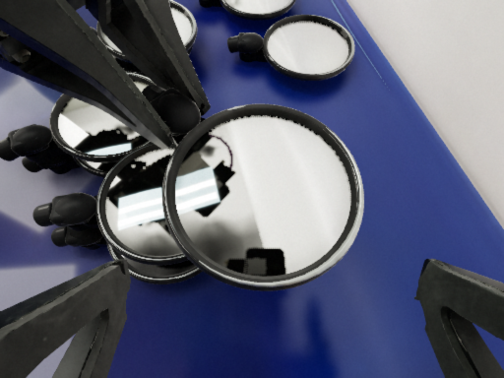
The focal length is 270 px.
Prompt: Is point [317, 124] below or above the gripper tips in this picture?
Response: above

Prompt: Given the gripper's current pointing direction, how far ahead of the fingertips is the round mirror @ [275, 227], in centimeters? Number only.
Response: 2.1

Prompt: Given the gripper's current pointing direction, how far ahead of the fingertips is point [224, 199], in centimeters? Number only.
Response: 2.9

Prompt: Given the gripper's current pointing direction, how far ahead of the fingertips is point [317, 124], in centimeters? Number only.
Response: 5.5

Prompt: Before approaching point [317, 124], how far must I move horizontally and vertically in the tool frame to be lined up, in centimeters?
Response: 2.3 to the right and 3.5 up

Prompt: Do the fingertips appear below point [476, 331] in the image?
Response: no

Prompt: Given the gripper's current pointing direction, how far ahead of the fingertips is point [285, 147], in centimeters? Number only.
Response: 4.8

